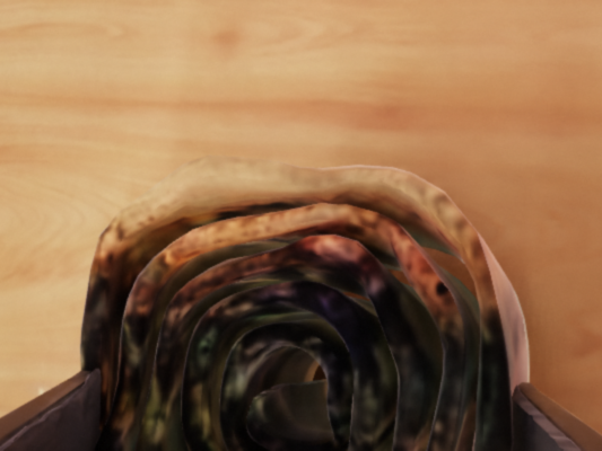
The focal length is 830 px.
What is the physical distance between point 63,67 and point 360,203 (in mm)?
141

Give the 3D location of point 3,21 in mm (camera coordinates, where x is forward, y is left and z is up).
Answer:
(261, 94, 65)

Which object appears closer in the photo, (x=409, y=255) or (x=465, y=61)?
(x=409, y=255)

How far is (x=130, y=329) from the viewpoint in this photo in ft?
0.481

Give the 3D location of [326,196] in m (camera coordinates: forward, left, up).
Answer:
(0.142, -0.004, 0.005)

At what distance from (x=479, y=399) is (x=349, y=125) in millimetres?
102

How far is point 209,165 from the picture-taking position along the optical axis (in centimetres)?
13.9

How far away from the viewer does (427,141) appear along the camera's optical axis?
0.207 metres

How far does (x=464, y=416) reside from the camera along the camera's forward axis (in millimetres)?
135

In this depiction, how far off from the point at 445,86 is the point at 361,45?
26 mm

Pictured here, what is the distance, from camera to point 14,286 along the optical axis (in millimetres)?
245

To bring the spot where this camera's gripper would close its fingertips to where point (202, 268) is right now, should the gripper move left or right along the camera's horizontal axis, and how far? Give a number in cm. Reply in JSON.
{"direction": "left", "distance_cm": 1.9}

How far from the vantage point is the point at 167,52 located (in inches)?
9.37

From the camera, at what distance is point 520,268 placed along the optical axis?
0.195 meters

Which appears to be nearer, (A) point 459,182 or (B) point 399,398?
(B) point 399,398

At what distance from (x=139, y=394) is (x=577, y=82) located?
12.4cm

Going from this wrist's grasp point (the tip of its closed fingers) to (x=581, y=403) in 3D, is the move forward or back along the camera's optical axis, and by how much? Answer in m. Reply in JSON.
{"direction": "forward", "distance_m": 0.043}

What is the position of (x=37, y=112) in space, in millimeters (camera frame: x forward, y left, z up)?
(251, 80, 35)

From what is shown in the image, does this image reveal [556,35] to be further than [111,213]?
No

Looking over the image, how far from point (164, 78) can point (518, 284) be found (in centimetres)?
11.5

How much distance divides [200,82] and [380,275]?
115 millimetres

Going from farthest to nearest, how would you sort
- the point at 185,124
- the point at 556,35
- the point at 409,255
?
1. the point at 185,124
2. the point at 556,35
3. the point at 409,255

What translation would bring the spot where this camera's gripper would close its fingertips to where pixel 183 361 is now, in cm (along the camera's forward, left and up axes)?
(1.3, 2.2, -0.1)

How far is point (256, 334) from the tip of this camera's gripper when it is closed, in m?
0.011

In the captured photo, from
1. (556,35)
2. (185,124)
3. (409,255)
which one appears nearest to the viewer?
(409,255)

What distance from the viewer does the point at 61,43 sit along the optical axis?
252 mm

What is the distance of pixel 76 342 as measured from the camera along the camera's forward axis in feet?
0.769
